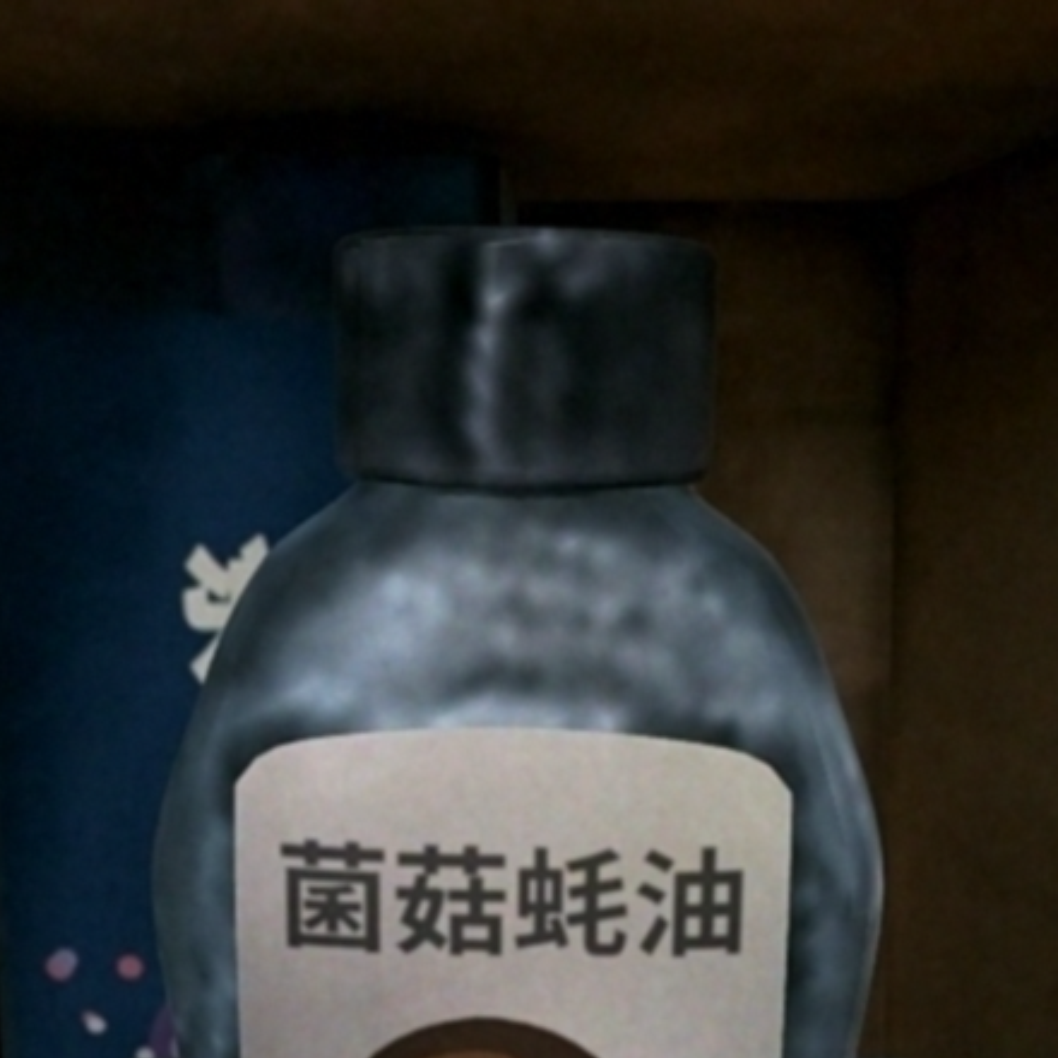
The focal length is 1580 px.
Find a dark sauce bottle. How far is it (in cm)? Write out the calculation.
Pixel: (518, 792)
Endpoints: (156, 932), (879, 932)
Size in the image = 879 - 156 = 723 px
Real size ~ 6.4 cm
Distance from the camera = focal length * real size / size in the image = 1580 * 6.4 / 723 = 14.0 cm
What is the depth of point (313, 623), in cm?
13.1
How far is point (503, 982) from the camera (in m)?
0.133
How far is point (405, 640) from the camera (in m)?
0.129
